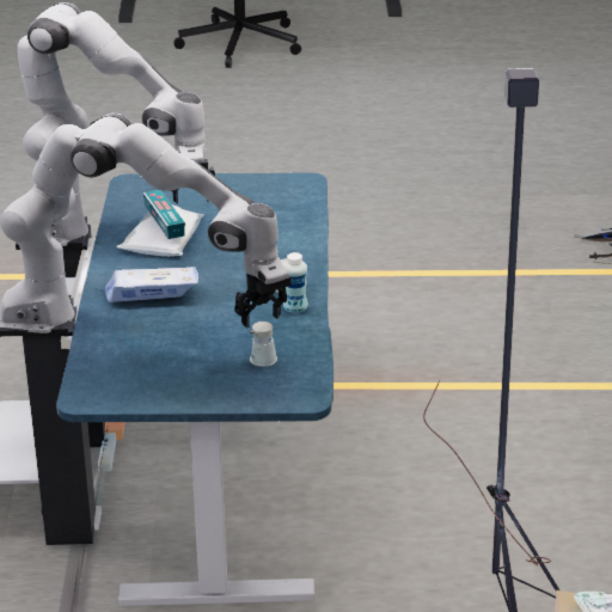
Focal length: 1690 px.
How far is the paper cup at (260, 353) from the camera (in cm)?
471.8
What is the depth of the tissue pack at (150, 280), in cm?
507.0
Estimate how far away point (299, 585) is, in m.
4.865
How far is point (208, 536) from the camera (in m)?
4.730
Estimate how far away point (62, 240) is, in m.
5.115
